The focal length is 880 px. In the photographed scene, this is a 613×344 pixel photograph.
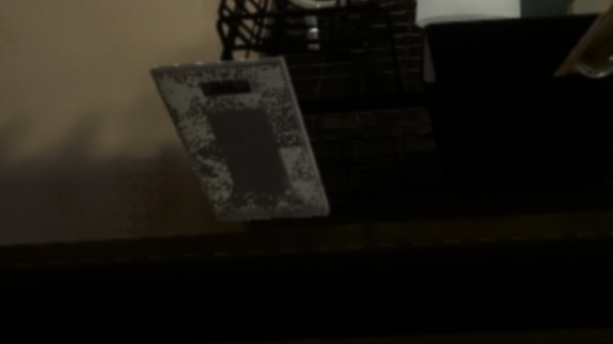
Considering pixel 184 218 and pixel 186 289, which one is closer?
pixel 186 289

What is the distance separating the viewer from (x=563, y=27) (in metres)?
0.629

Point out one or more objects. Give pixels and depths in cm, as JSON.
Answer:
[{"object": "black dish rack", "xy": [506, 116], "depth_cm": 61.7}]

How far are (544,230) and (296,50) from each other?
0.203 m

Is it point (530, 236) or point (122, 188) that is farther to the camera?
point (122, 188)

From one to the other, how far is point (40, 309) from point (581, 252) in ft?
1.221

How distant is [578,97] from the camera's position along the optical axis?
59.4 centimetres

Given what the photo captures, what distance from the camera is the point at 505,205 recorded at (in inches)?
26.48

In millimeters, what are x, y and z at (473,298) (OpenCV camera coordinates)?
(111, 84, 574)

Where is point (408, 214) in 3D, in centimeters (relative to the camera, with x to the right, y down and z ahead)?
(8.1, 3.4, 68.8)

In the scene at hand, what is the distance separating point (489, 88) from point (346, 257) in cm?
15.5

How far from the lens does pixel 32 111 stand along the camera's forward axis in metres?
0.874

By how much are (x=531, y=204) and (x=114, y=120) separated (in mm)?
398

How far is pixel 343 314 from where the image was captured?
1.980 feet

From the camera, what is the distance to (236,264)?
1.876ft

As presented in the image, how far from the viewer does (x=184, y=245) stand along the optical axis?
584mm

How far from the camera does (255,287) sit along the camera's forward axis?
0.589 m

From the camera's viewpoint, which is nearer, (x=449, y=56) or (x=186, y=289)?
(x=186, y=289)
